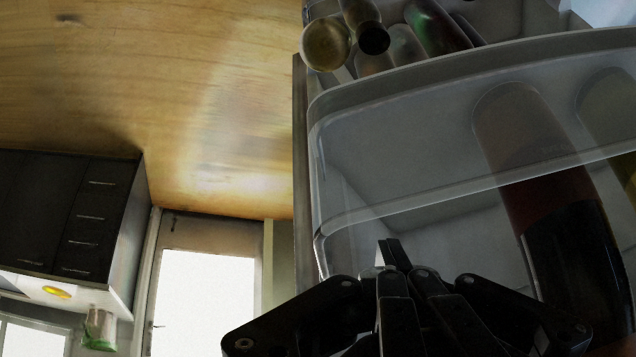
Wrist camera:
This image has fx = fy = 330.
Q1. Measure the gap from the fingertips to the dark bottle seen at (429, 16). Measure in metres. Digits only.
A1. 0.321

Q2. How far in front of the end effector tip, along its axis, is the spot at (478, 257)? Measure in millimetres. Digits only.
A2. 125

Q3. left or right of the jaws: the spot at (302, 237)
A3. left

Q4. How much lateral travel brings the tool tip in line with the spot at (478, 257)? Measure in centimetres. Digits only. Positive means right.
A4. 12.4

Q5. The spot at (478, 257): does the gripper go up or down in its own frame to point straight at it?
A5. down

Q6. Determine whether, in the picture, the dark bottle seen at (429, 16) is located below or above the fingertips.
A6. above

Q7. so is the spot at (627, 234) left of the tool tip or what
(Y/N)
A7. N

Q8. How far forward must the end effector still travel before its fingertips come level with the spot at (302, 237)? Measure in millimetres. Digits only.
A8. 131

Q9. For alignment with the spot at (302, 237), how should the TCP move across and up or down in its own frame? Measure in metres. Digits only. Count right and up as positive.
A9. [-0.054, -0.042]

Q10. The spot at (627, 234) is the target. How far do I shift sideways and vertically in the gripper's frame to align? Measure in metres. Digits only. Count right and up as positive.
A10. [0.276, -0.014]

